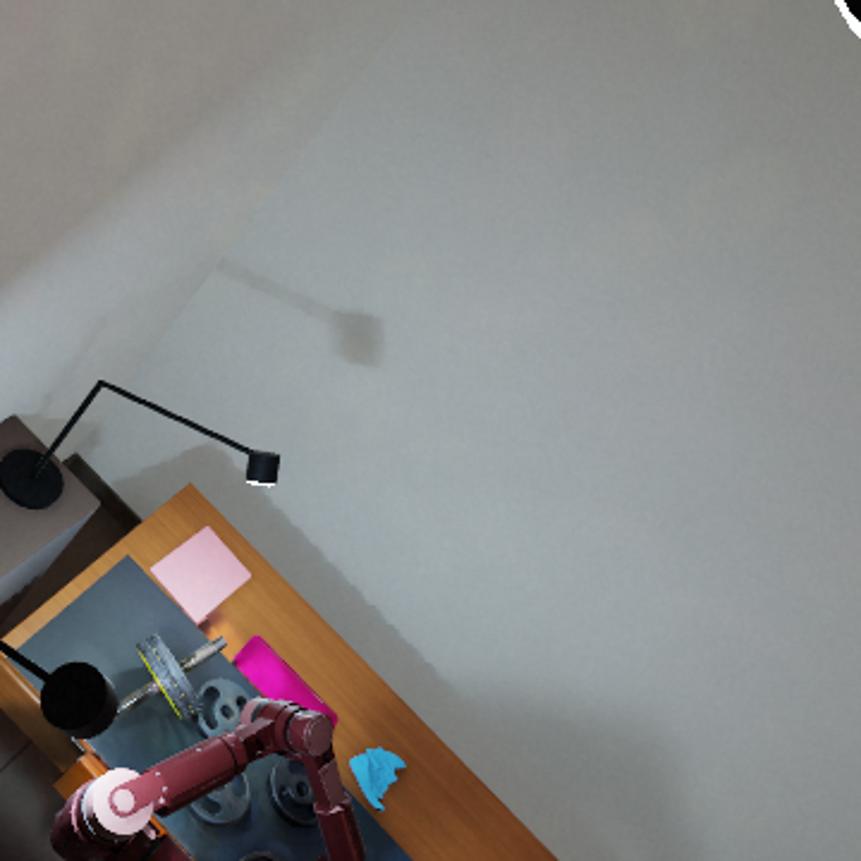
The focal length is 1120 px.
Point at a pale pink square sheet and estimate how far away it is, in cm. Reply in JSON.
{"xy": [192, 579], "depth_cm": 237.5}
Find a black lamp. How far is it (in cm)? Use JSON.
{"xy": [41, 477], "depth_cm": 232.1}
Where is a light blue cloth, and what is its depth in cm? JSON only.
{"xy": [381, 766], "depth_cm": 235.9}
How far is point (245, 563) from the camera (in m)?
2.497
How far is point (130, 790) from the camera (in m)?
1.450
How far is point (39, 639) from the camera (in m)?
2.089
